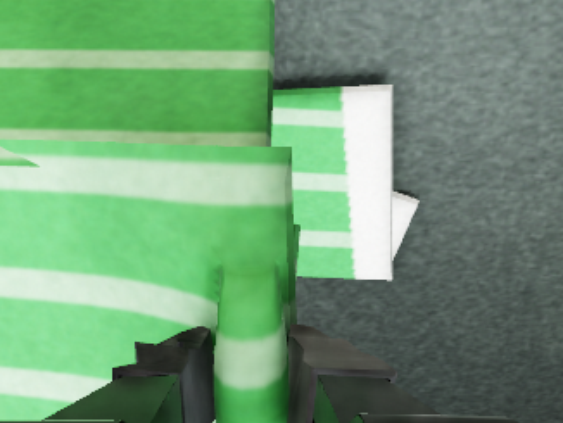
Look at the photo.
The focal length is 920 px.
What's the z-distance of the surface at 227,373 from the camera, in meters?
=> 0.157
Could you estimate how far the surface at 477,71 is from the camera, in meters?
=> 0.325
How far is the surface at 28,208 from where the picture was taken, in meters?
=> 0.194
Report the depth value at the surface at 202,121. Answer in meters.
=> 0.193
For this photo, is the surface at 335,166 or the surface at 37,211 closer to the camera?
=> surface at 37,211
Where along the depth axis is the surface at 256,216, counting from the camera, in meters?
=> 0.171
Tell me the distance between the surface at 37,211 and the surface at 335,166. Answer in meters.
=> 0.157
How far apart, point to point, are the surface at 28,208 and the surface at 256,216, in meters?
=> 0.054
